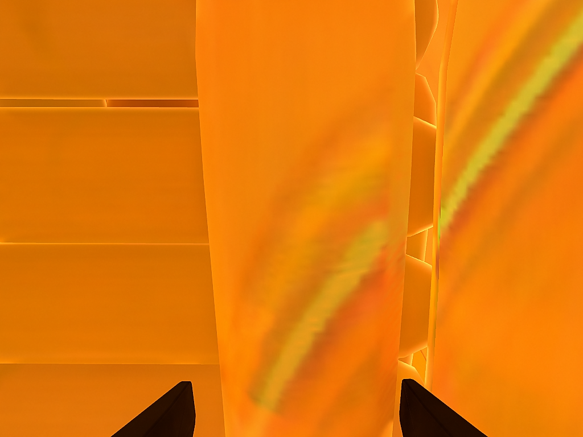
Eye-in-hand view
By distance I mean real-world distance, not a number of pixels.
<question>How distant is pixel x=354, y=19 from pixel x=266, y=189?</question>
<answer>0.034 m</answer>
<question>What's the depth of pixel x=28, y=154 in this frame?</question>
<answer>0.123 m</answer>
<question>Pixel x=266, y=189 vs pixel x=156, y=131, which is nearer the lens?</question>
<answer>pixel x=266, y=189</answer>
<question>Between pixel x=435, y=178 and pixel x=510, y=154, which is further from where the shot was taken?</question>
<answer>pixel x=435, y=178</answer>
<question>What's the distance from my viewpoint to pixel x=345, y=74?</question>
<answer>0.067 m</answer>
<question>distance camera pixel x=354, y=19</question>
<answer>0.066 m</answer>
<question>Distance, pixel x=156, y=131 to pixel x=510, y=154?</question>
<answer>0.103 m</answer>
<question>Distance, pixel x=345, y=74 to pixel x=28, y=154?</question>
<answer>0.110 m</answer>
